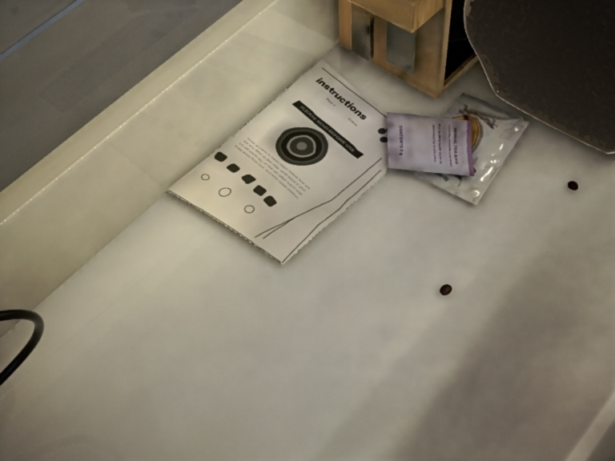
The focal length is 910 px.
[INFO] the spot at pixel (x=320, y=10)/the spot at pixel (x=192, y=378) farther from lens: The spot at pixel (x=320, y=10).
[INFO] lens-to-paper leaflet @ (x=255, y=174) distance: 30.4 inches.
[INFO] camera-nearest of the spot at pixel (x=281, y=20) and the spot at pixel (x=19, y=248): The spot at pixel (x=19, y=248).
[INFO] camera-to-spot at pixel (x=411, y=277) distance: 28.0 inches.
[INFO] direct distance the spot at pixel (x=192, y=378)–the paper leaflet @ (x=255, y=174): 7.6 inches.
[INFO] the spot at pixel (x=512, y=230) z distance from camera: 28.8 inches.
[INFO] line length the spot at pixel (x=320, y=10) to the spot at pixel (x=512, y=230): 10.4 inches.
